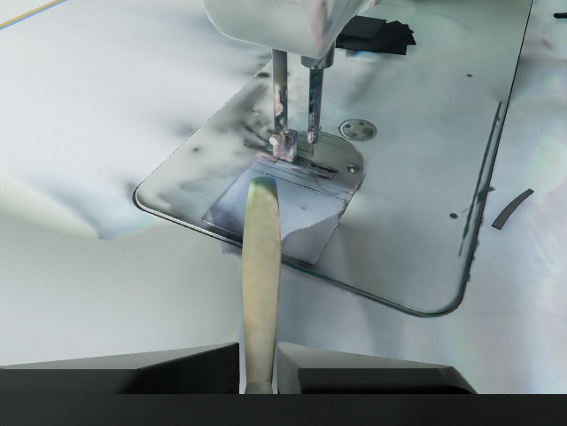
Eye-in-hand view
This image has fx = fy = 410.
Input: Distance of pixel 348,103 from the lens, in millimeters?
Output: approx. 280 mm
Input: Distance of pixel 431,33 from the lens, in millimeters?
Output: approx. 353 mm
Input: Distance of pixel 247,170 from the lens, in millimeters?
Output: approx. 232 mm
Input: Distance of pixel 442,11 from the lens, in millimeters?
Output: approx. 383 mm
